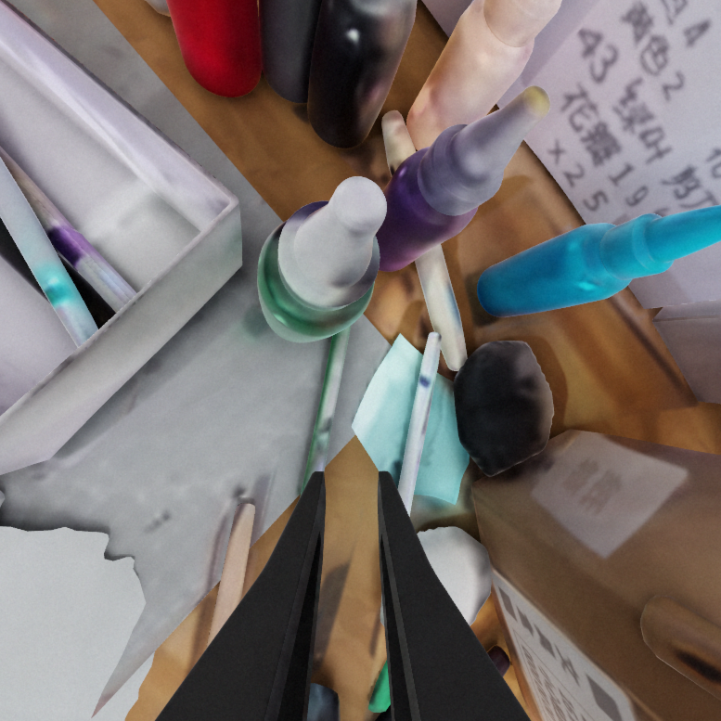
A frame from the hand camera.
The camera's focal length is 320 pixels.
Distance between the white pen @ <412, 444> and the wooden stick @ <242, 532> please
Measure in centimetres. Just the number. 8.6
Okay, the red paint bottle @ <218, 51> versus pixel <354, 135>: which one's closer to the camera? red paint bottle @ <218, 51>
Distance from camera to pixel <566, 630>: does it exceed 9 centimeters? Yep
i need the depth for the green pencil @ <324, 432>
Measure in centimetres. Just the number. 15.0
